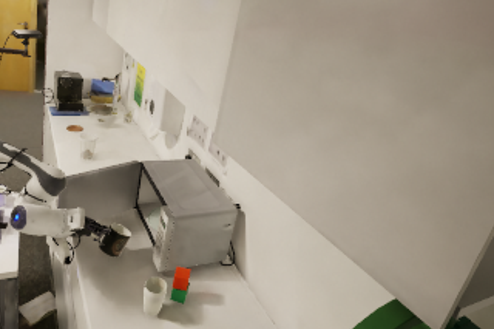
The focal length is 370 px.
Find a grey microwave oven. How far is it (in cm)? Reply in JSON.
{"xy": [189, 209], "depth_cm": 133.6}
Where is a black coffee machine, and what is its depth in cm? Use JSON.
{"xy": [62, 90], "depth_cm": 268.3}
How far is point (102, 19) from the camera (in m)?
2.450
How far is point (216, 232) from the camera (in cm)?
138.8
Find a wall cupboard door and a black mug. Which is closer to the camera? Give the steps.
Wall cupboard door: pixel (138, 20), depth ≈ 171.1 cm
Black mug: pixel (115, 249), depth ≈ 134.4 cm
Compare the depths: 134.4 < 171.1
Closer to the camera: black mug
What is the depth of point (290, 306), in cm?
117.2
